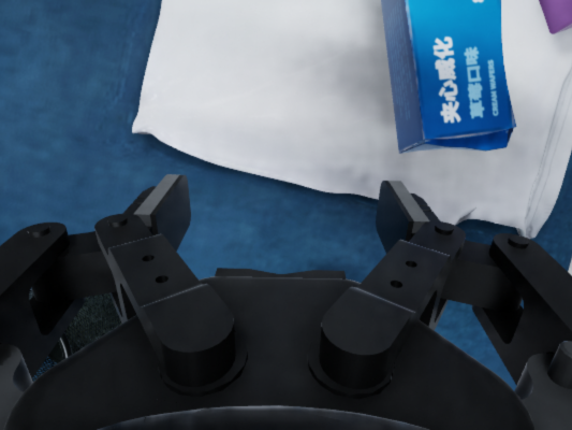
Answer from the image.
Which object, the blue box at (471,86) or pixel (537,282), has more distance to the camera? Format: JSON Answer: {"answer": "blue box at (471,86)"}
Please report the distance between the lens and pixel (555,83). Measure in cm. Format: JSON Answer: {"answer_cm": 32.8}
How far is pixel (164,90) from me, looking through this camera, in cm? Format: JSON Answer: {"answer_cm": 31.8}
